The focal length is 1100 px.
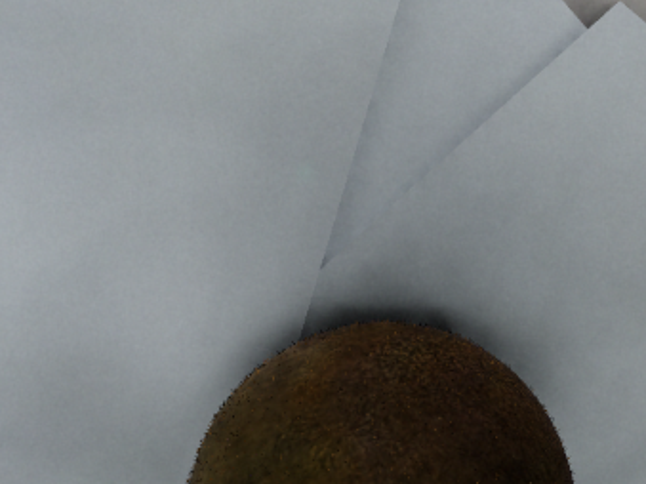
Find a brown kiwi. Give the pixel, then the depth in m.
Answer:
[326,475], 0.139 m

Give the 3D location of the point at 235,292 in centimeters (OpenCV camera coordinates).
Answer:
(-1.3, 0.8, 17.1)

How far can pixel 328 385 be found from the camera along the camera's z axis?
0.485ft

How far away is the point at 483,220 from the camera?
160mm

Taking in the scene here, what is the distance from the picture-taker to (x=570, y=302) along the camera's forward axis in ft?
0.559

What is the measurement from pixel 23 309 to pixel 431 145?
7.0 cm

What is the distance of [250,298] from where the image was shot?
0.564ft

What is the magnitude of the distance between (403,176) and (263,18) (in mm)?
33

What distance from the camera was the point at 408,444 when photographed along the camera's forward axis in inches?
5.54

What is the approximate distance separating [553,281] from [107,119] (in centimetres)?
7.0

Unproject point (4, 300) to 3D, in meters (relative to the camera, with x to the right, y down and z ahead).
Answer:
(-0.049, 0.009, 0.175)

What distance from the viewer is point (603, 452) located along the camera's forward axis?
0.195 metres

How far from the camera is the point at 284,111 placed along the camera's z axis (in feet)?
0.488

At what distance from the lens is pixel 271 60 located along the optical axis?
0.471 ft
